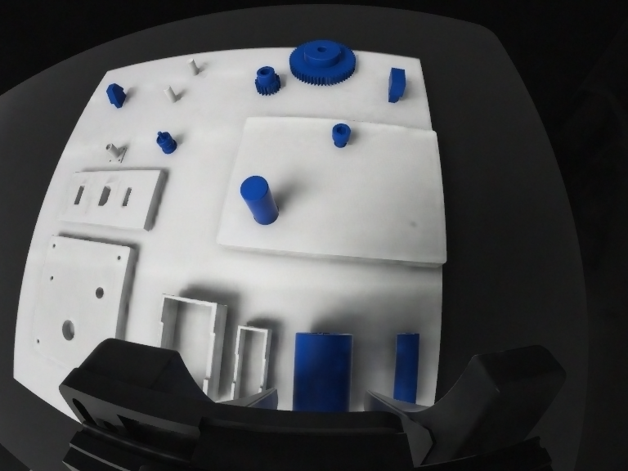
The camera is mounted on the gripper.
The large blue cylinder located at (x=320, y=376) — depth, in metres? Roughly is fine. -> Looks like 0.14 metres.
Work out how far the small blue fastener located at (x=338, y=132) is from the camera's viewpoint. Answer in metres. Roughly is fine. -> Somewhere near 0.19 metres.
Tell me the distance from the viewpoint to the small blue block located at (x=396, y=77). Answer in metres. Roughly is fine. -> About 0.21 metres.
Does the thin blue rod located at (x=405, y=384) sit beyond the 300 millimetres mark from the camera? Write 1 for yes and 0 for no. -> 0
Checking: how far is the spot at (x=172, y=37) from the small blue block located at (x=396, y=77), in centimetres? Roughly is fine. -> roughly 30 centimetres
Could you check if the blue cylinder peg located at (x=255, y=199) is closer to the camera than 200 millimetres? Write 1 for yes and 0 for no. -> 1
